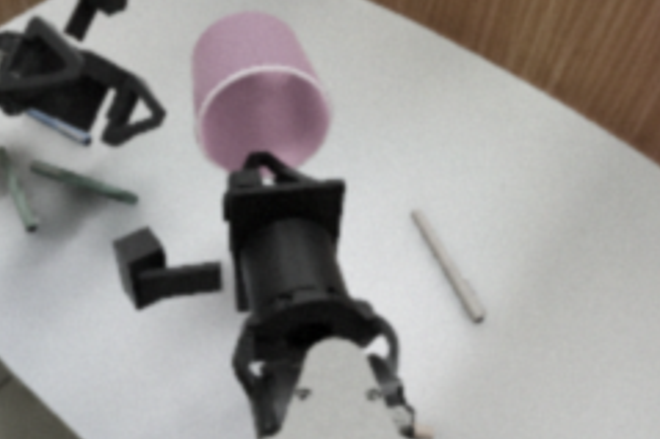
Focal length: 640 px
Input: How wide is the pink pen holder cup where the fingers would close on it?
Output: 3.3 inches
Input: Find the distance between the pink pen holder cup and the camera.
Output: 19.1 inches
